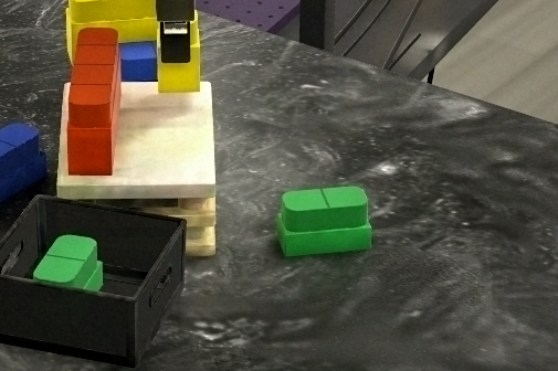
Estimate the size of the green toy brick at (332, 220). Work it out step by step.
Physical size ~ 6.4 cm
Edge pixels: (277, 225), (366, 217)
Apparent size = sqrt((366 - 277)**2 + (225 - 217)**2) = 89 px
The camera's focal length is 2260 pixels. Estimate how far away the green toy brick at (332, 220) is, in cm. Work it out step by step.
Distance = focal length * physical size / apparent size = 2260 * 6.4 / 89 = 162.5 cm
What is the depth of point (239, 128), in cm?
177.0
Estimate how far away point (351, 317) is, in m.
1.531
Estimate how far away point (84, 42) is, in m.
1.639
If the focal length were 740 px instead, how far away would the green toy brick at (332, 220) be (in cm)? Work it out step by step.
Distance = focal length * physical size / apparent size = 740 * 6.4 / 89 = 53.2 cm
